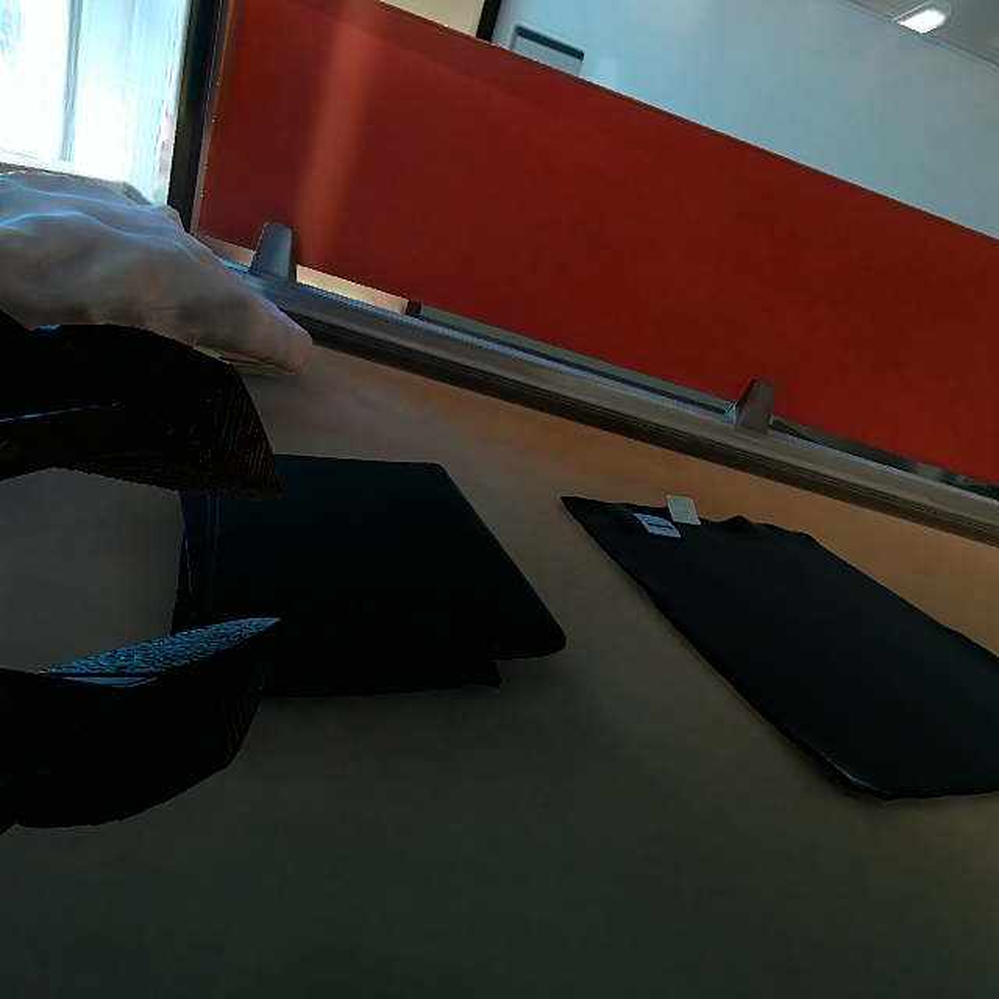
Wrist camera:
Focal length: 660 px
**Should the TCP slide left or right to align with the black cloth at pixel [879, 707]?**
right

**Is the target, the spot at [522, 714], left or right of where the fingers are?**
right

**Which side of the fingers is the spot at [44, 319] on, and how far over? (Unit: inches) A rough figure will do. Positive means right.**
-10

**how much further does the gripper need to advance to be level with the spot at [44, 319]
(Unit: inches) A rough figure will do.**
8

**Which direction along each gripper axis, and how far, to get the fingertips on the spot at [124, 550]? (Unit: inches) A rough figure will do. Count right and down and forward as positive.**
(-4, +0, +3)

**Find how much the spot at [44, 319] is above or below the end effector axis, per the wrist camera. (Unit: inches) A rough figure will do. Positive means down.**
-6

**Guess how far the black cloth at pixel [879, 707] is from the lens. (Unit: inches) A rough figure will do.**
15

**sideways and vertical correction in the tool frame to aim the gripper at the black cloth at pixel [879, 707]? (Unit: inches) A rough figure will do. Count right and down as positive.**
(+10, +4)

